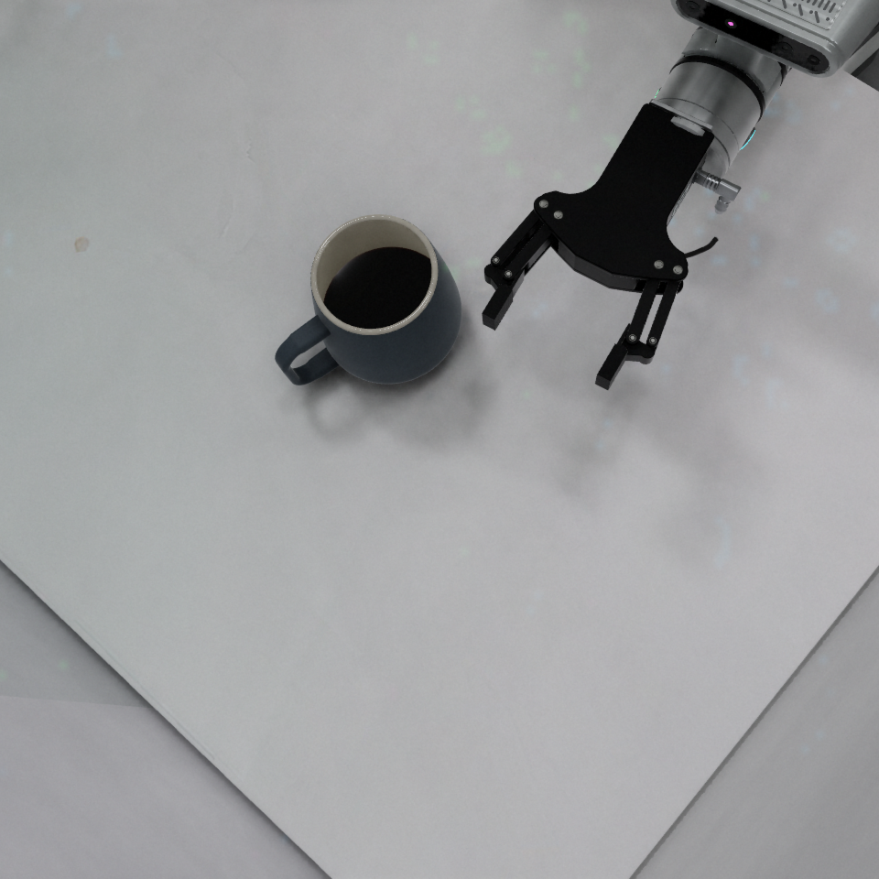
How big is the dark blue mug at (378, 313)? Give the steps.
Real size: about 10.4 cm
Edge pixels: (354, 375), (414, 225)
Size in pixels = sqrt((414 - 354)^2 + (375 - 225)^2) = 162 px
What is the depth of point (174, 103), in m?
0.847
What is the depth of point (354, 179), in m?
0.809
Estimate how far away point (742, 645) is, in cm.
69.4
